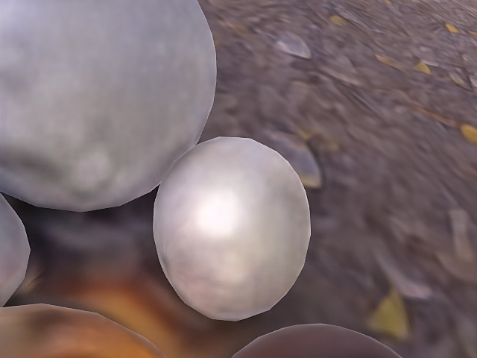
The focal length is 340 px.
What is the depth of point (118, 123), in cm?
9.9
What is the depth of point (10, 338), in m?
0.07
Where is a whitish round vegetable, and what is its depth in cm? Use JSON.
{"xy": [244, 252], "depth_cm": 10.0}
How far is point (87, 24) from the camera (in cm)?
9.0
